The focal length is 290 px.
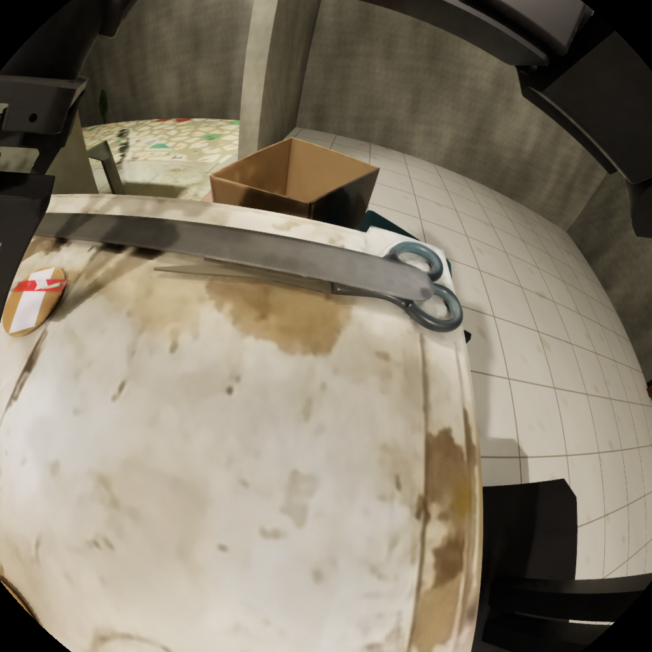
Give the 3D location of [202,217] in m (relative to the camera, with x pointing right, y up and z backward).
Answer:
(-0.086, 0.076, -0.176)

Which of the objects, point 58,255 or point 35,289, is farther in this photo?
point 58,255

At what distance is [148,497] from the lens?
80mm

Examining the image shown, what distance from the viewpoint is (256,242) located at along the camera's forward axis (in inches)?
6.17

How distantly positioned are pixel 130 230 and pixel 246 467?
16.1 centimetres

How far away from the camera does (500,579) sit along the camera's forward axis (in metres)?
0.35

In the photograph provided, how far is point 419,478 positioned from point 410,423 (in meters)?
0.03

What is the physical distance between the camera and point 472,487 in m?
0.11

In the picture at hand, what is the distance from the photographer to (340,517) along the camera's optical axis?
9.2cm

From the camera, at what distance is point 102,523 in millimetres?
67

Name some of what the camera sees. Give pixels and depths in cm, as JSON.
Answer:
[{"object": "scissors", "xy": [426, 319], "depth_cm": 14.9}, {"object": "long dark grey strip", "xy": [289, 251], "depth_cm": 15.7}]

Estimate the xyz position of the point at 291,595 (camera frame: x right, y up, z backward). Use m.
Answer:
(-0.012, -0.097, -0.070)

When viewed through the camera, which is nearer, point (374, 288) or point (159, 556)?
point (159, 556)

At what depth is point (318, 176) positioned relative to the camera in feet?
2.77

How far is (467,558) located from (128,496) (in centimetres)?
14.4

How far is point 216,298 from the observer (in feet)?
0.46

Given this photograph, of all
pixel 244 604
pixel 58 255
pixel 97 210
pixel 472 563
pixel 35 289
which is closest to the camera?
pixel 244 604
